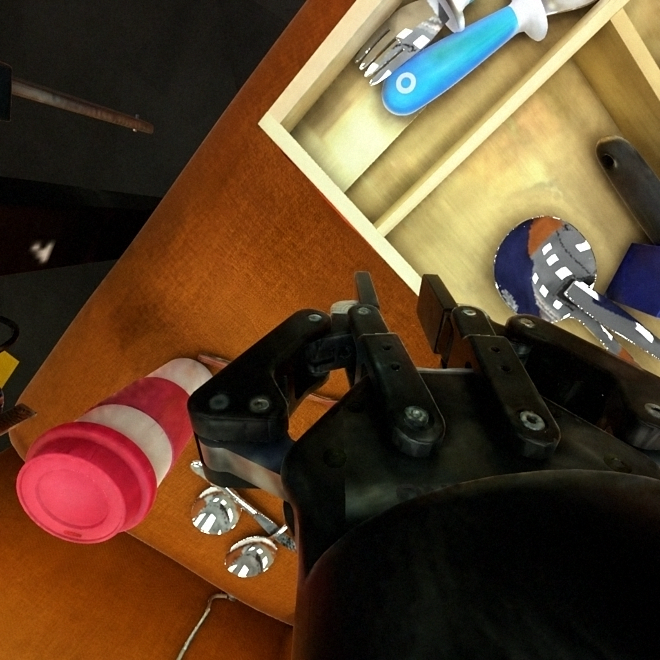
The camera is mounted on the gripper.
The segment joining the white handled fork at column 405, row 26 and the silver utensil at column 579, row 292 has a length of 7.4 in.
From the lens, the white handled fork at column 405, row 26 is about 7.1 in away.
Between the silver utensil at column 579, row 292 and the blue handled utensil at column 430, row 72, the one lying at greater depth is the silver utensil.
Along the camera's viewing axis, point column 432, row 212 is 8.9 in out.
Between point column 617, row 199 and point column 427, row 181, the lens is nearest to point column 427, row 181.
The z-distance from the camera to point column 240, row 0 is 26.1 in.
Along the camera's viewing axis, point column 4, row 127 is 30.1 in out.
